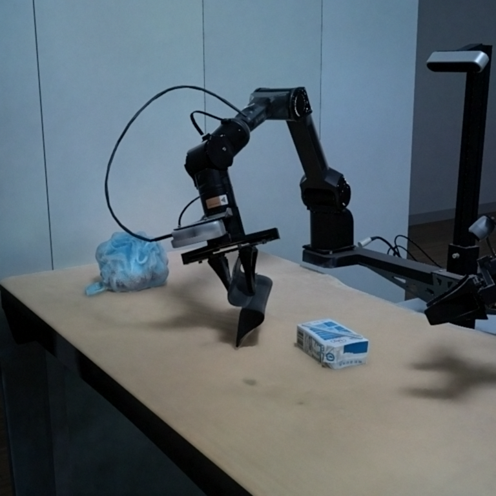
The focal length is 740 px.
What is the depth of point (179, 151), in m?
1.78
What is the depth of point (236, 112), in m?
1.87
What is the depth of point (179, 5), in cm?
171.1
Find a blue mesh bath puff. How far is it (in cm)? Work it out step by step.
Pixel: (130, 254)
Edge pixels: (97, 263), (168, 257)
Apparent span = sqrt((168 - 97)^2 + (263 - 257)^2) = 71 px
Physical span: about 14.5 cm
Distance from the camera = focal length * physical span / apparent span = 740 * 14.5 / 71 = 151.1 cm
